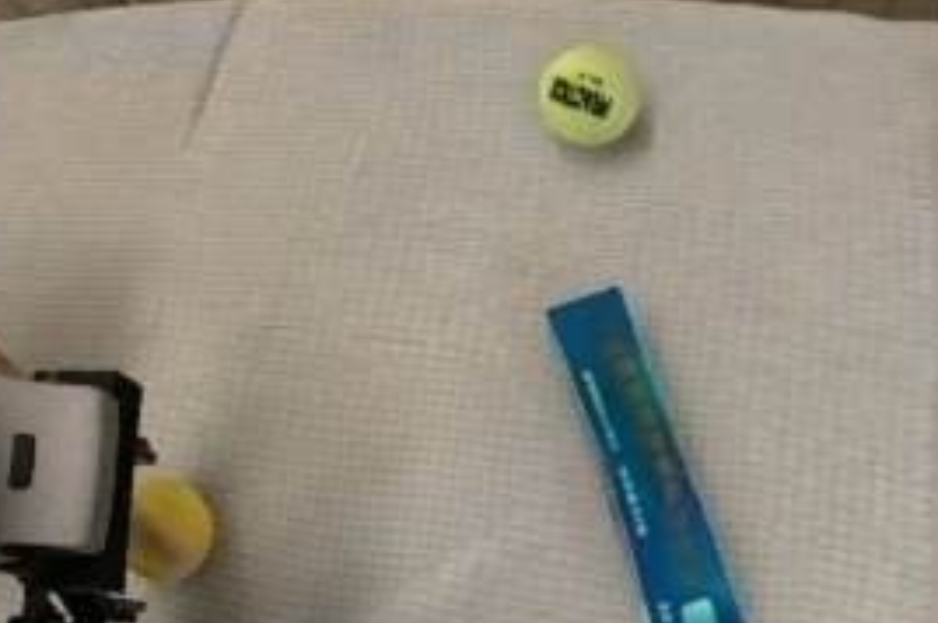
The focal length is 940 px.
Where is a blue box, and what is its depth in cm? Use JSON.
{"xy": [649, 481], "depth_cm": 50.6}
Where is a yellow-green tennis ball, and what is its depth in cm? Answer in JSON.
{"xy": [593, 99], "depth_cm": 55.9}
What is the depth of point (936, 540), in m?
0.539
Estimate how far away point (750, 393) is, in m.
0.569
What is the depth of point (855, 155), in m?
0.603
